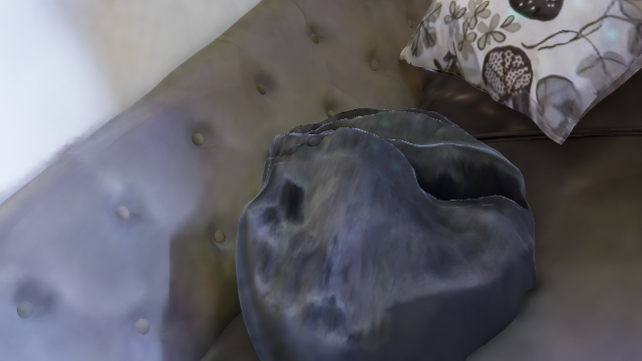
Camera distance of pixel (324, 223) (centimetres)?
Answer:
75
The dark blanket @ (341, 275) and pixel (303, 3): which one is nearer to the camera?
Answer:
dark blanket @ (341, 275)
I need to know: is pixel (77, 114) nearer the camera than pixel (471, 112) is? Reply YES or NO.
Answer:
YES
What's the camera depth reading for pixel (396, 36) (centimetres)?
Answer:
130
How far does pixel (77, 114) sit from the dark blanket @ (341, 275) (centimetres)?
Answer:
53
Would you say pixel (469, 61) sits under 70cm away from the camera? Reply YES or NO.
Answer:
NO
